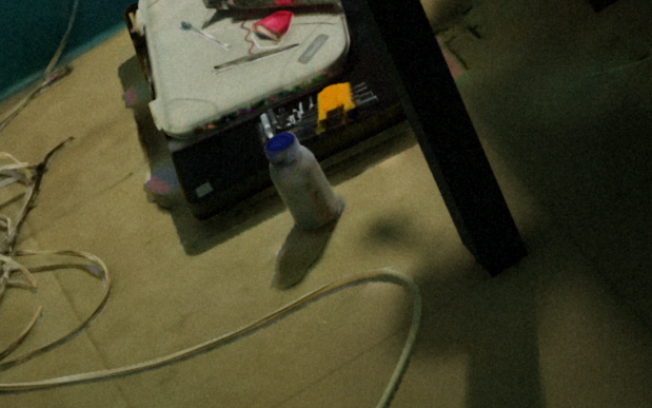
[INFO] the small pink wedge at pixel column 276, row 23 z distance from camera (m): 3.1
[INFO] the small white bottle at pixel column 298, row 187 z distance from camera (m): 2.9
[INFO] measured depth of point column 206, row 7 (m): 3.1
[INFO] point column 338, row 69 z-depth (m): 3.0
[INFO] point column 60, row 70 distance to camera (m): 3.3
